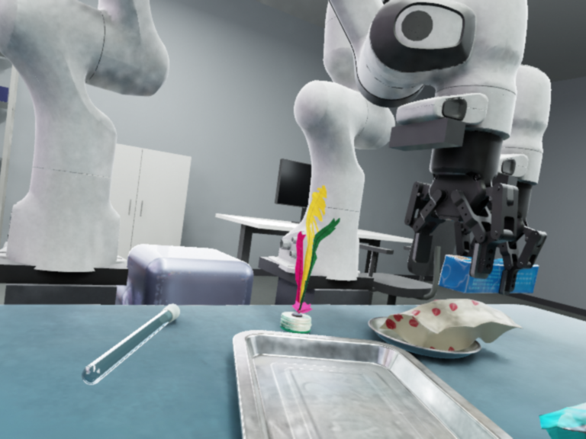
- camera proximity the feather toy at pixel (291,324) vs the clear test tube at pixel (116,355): the clear test tube
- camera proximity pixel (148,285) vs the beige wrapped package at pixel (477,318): the beige wrapped package at pixel (477,318)
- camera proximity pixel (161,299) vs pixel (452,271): pixel (452,271)
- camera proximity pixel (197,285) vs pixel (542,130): pixel (542,130)
